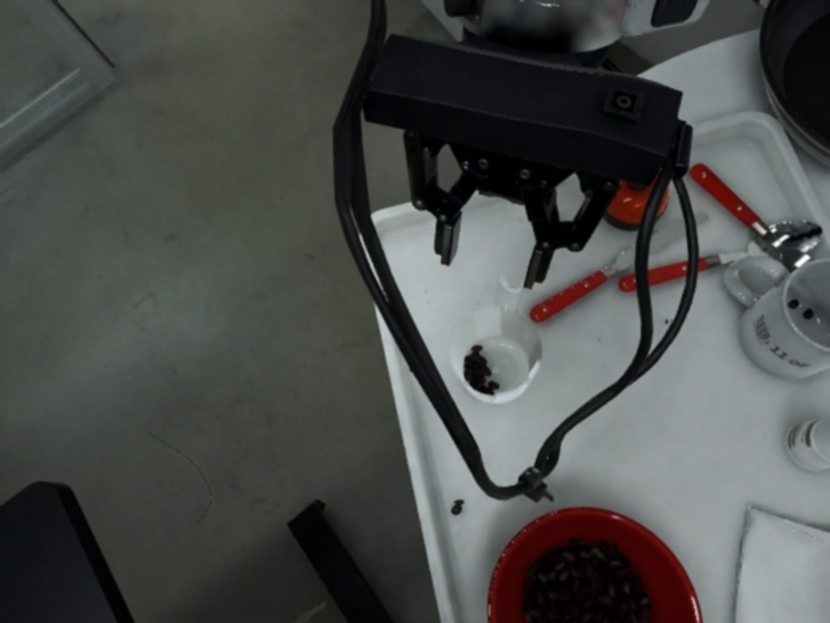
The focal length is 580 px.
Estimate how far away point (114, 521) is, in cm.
133.8
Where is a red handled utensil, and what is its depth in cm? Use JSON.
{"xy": [796, 257], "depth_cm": 56.3}
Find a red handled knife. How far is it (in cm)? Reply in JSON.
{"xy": [540, 310], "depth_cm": 58.5}
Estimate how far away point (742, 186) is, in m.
0.61
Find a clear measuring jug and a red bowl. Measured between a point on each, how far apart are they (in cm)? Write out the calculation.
Clear measuring jug: pixel (514, 367), depth ≈ 57.8 cm
Red bowl: pixel (681, 596), depth ≈ 45.6 cm
Gap across the image ≈ 20.0 cm
Depth gap = 57.8 − 45.6 = 12.2 cm
Distance = √(gap across the image² + depth gap²) = √(20.0² + 12.2²) = 23.4 cm
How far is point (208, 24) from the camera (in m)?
1.78
